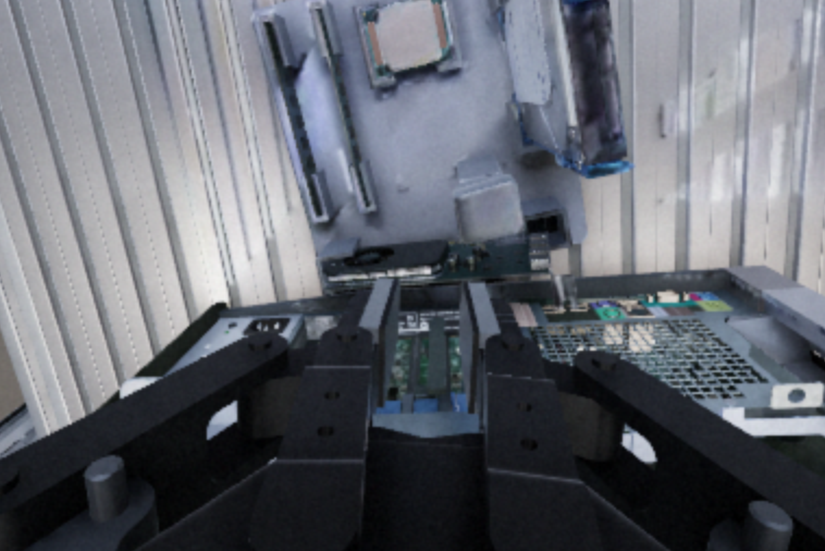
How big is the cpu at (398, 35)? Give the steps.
Real size ~ 5.3 cm
Edge pixels: (370, 43), (445, 24)
Size in the image = sqrt((445 - 370)**2 + (43 - 24)**2) = 77 px
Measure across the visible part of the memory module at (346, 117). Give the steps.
Real size ~ 13.4 cm
Edge pixels: (321, 13), (367, 204)
Size in the image = sqrt((367 - 321)**2 + (204 - 13)**2) = 196 px
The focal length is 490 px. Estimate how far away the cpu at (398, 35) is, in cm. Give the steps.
Depth = focal length * real size / size in the image = 490 * 5.3 / 77 = 33.7 cm
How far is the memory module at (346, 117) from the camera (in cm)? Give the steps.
Depth = focal length * real size / size in the image = 490 * 13.4 / 196 = 33.5 cm
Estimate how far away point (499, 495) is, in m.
0.059
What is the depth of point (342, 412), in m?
0.078
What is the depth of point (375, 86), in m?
0.345
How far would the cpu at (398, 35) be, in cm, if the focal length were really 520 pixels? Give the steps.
Depth = focal length * real size / size in the image = 520 * 5.3 / 77 = 35.8 cm
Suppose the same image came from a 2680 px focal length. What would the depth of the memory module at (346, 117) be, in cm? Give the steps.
Depth = focal length * real size / size in the image = 2680 * 13.4 / 196 = 183.2 cm
